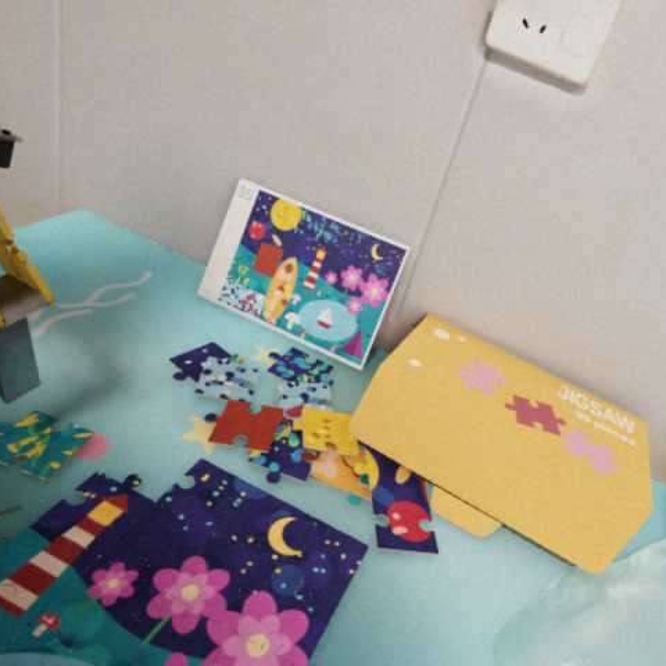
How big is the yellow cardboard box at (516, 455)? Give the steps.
Actual size ~ 22.7 cm
Edges: (370, 383), (645, 520)
Size in pixels = sqrt((645 - 370)**2 + (520 - 383)**2) = 307 px
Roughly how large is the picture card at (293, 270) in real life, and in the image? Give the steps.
Actual size ~ 17.7 cm
Edges: (218, 240), (385, 308)
Size in pixels = sqrt((385 - 218)**2 + (308 - 240)**2) = 180 px
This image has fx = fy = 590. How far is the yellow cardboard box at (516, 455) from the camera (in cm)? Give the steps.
Distance = focal length * actual size / size in pixels = 590 * 22.7 / 307 = 43.6 cm
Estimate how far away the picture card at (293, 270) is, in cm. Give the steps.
Distance = focal length * actual size / size in pixels = 590 * 17.7 / 180 = 58.0 cm
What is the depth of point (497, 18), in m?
0.425
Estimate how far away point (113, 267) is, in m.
0.569
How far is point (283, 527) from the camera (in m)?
0.386
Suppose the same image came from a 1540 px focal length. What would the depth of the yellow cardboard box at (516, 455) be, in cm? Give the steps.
Distance = focal length * actual size / size in pixels = 1540 * 22.7 / 307 = 113.9 cm
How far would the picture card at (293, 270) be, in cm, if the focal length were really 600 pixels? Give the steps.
Distance = focal length * actual size / size in pixels = 600 * 17.7 / 180 = 59.0 cm
